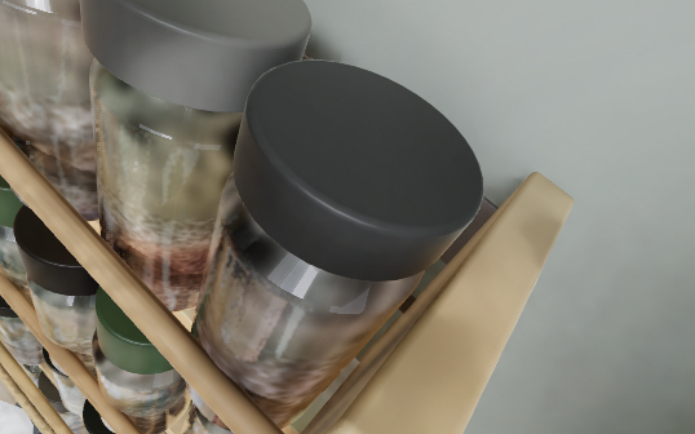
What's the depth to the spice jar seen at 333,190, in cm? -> Somewhere near 5.9 cm.
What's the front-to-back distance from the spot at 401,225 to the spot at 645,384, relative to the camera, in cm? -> It's 6.8 cm farther away.
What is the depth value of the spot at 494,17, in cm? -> About 11.0 cm from the camera.
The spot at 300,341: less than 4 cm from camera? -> Nope
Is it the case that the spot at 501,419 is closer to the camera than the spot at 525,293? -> Nope
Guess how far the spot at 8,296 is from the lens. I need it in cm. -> 21.6 cm from the camera.
